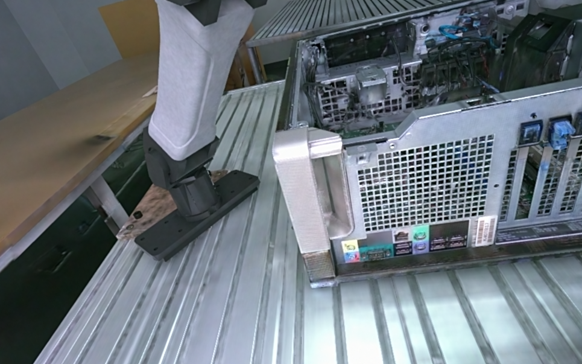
- What distance separates the perforated metal panel at column 569, row 196 from the camera (mm)?
= 314
- I'd like the distance from the camera to the surface at column 512, row 206. Use mm.
= 322
- How far back from the lens is the surface at column 193, row 153 (mm)?
= 414
- Determine the distance from the surface at column 75, row 354 to the perforated metal panel at column 569, row 196. Use mm.
= 537
- Compare the surface at column 75, row 354 with the surface at column 521, row 122: which one is closer to the camera?
= surface at column 521, row 122
- Of the surface at column 204, row 35 and the surface at column 505, row 241, which sits deeper in the scene?
= surface at column 505, row 241
- The surface at column 521, row 122 from the surface at column 204, row 35, distance (mm)?
= 251
